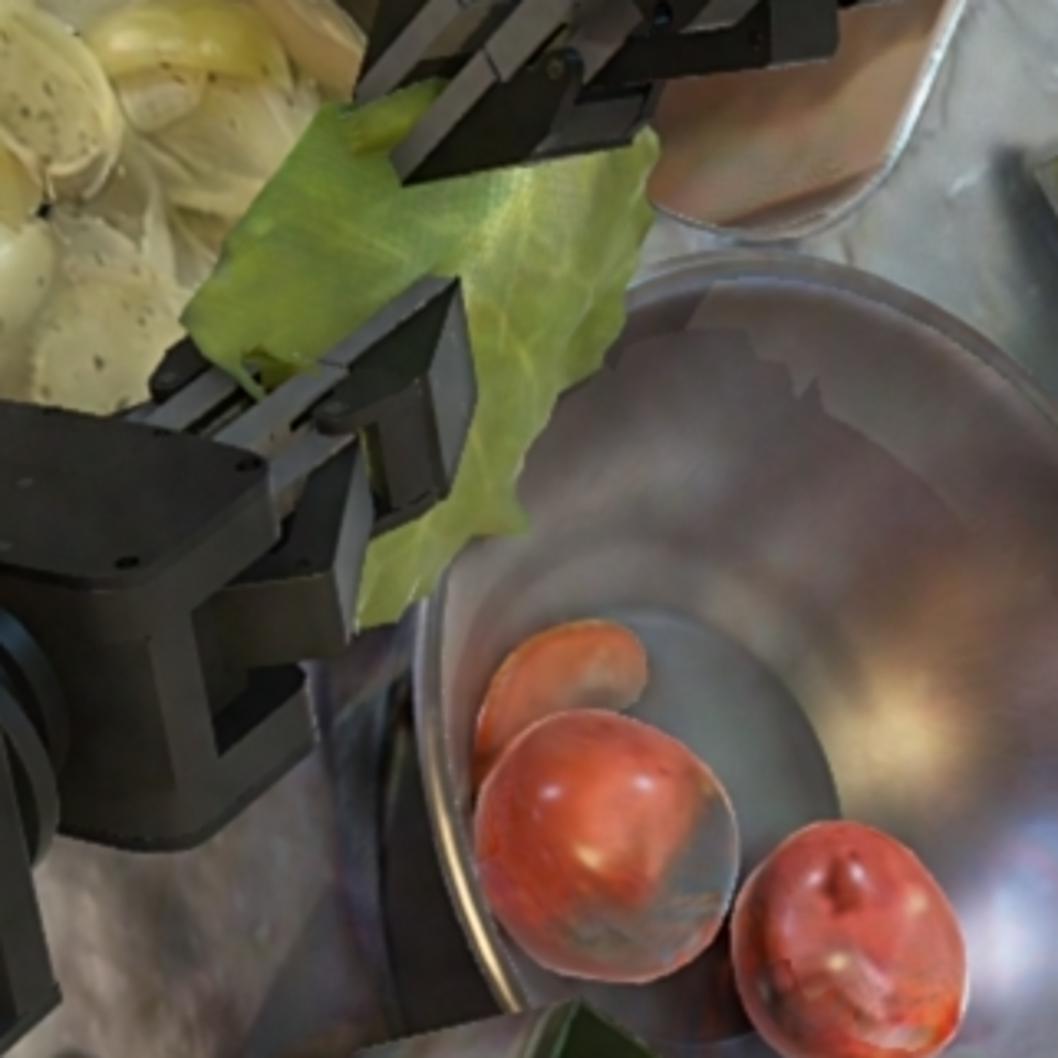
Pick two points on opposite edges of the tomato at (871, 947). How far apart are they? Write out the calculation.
Real size ≈ 5.8 cm
Edges: (731, 947), (965, 947)
Apparent size = 965 - 731 = 234 px
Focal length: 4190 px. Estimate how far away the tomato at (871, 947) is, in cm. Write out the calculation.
Depth = focal length · real size / apparent size = 4190 · 5.8 / 234 = 103.9 cm
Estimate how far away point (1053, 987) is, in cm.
107.1
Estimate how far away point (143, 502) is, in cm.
69.5
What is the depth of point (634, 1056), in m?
0.858
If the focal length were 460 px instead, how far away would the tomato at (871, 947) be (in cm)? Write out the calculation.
Depth = focal length · real size / apparent size = 460 · 5.8 / 234 = 11.4 cm
